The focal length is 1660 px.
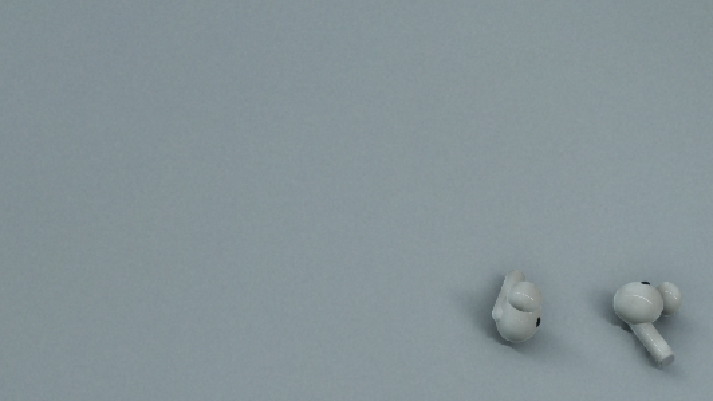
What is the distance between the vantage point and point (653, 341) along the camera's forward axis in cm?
52.5

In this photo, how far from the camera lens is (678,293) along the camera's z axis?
1.757 ft

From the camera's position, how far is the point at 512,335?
508mm

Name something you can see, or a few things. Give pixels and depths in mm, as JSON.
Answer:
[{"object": "small white earbud", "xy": [515, 294], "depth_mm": 505}]

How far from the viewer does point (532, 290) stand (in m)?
0.506

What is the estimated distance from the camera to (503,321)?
50.8 cm

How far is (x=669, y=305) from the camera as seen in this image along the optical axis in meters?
0.534
